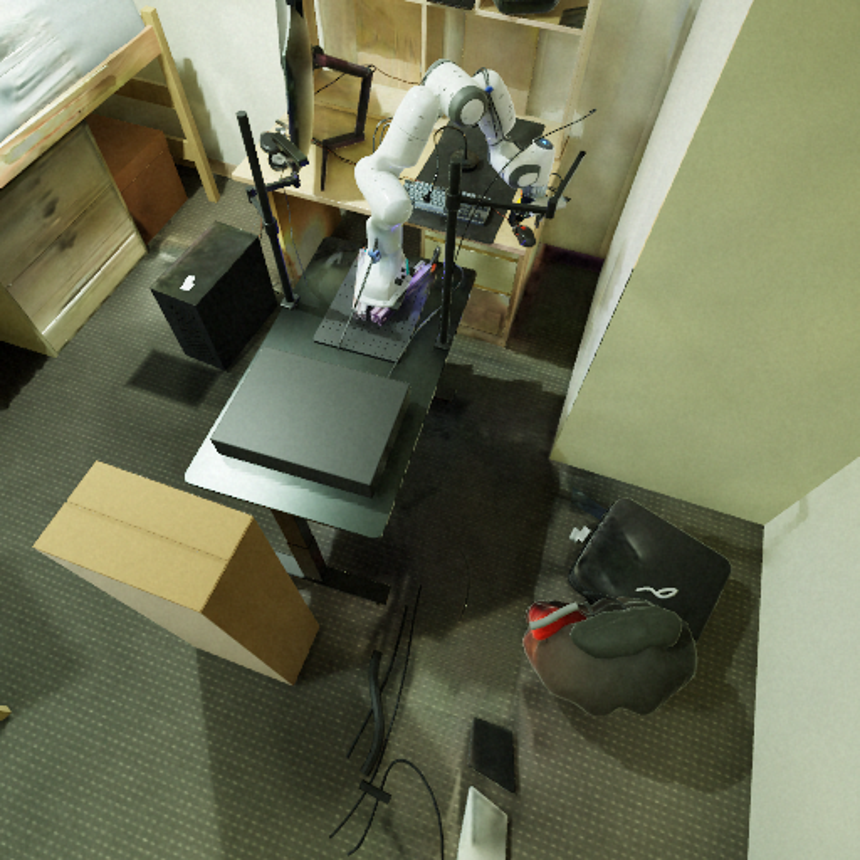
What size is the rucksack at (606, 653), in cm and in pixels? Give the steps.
True size ≈ 54.2 cm
Edges: (526, 653), (697, 653)
Size in pixels = 697 − 526 = 171 px
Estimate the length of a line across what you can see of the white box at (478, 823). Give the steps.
True size ≈ 13.8 cm
Edges: (463, 822), (507, 827)
Size in pixels = √((507 − 463)² + (827 − 822)²) = 44 px
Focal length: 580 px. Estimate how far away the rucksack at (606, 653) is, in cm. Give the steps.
Depth = focal length × true size / size in pixels = 580 × 54.2 / 171 = 183.8 cm
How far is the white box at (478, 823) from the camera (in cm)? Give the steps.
Depth = focal length × true size / size in pixels = 580 × 13.8 / 44 = 181.9 cm
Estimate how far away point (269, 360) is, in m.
1.763
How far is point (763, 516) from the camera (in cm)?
236.4
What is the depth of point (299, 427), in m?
1.642
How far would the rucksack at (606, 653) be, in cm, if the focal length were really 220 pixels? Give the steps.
Depth = focal length × true size / size in pixels = 220 × 54.2 / 171 = 69.7 cm
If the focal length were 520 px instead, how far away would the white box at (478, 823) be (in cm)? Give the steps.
Depth = focal length × true size / size in pixels = 520 × 13.8 / 44 = 163.1 cm
